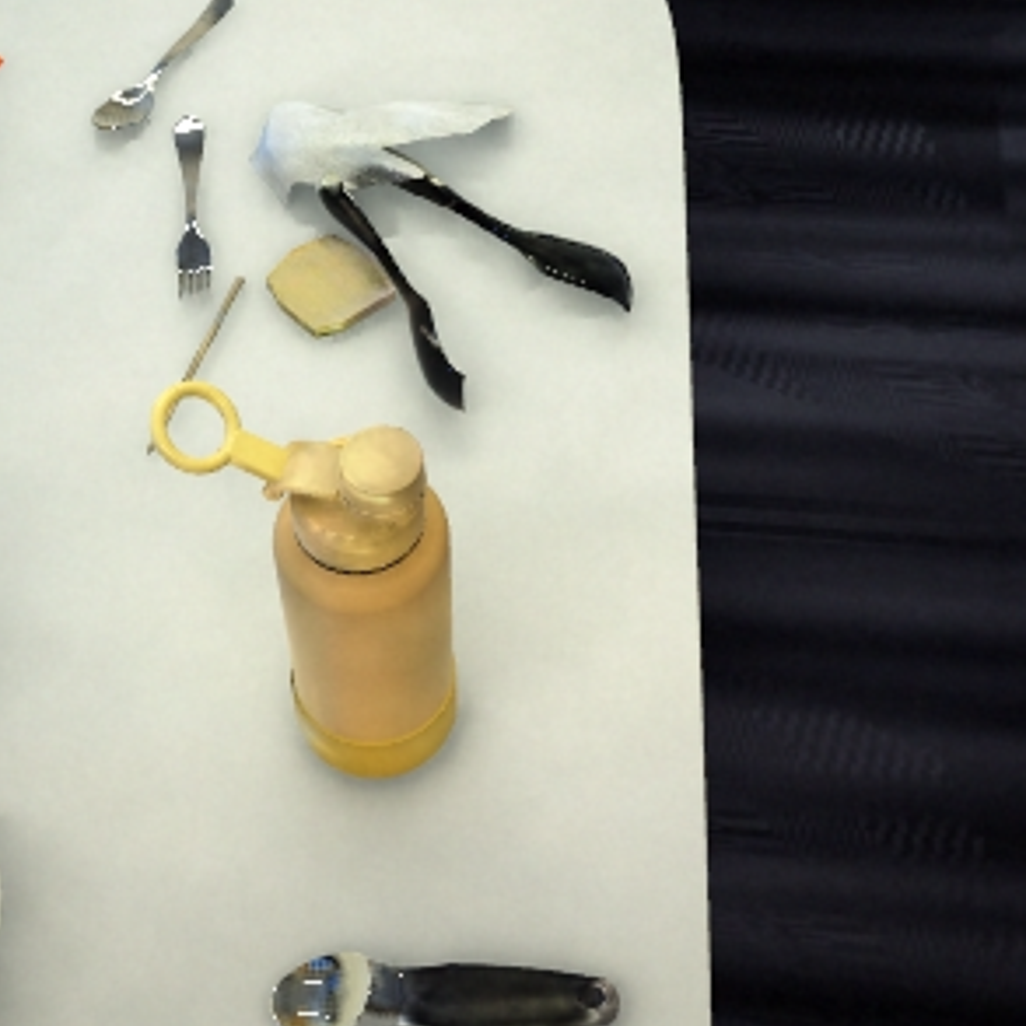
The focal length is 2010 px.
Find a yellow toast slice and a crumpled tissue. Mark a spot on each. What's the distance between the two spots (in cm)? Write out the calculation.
Yellow toast slice: pixel (334, 267), depth ≈ 132.8 cm
Crumpled tissue: pixel (292, 134), depth ≈ 136.8 cm
Difference in the image plane ≈ 9.8 cm
Depth difference = 136.8 - 132.8 = 4.0 cm
Distance = sqrt(difference in the image plane^2 + depth difference^2) = sqrt(9.8^2 + 4.0^2) = 10.6 cm
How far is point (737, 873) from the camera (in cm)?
186.4
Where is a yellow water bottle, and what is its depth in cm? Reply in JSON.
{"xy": [386, 541], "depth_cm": 94.9}
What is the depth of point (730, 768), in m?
1.93
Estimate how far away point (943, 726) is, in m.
1.93
